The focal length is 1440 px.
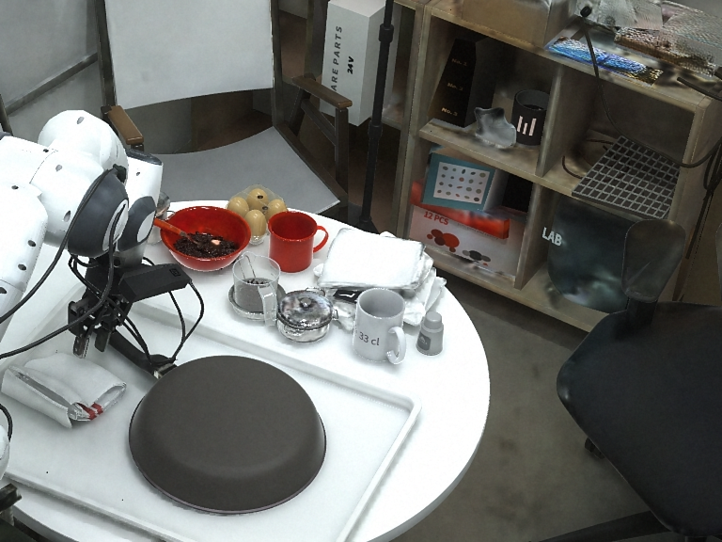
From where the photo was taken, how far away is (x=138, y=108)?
3.754m

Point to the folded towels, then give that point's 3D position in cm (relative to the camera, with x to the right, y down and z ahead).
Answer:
(359, 264), at (-0.2, -1.1, 254.4)

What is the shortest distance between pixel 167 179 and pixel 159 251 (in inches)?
31.89

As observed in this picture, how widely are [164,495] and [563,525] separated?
125.5cm

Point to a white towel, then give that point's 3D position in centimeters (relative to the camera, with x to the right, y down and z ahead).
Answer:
[74,394], at (-45.0, 19.4, 225.4)

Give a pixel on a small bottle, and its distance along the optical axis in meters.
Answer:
(431, 325), 2.442 meters

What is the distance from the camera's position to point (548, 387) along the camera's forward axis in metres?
3.506

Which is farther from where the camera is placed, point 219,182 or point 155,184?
point 219,182

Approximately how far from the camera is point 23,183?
1.688 m

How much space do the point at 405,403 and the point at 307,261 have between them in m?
0.394

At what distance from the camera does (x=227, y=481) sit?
213.0 centimetres

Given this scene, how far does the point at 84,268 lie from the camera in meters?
2.576

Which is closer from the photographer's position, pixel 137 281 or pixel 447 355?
pixel 137 281

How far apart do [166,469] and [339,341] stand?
1.498 ft

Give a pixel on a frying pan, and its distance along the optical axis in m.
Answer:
(230,411), 2.223 m

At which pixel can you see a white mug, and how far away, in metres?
(381, 304), 2.469 metres

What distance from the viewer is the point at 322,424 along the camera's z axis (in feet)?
7.553

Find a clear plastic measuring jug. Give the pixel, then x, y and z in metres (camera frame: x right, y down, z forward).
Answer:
[243,268], at (-0.207, -0.004, 2.514)

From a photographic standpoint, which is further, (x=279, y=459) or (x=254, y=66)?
(x=254, y=66)

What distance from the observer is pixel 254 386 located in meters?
2.270

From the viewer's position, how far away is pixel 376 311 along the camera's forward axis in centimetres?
248.0

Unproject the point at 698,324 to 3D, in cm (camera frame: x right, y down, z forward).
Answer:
(69.9, 11.0, 296.9)

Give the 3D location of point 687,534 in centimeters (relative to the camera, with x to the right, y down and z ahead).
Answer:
(58.3, 46.9, 256.3)
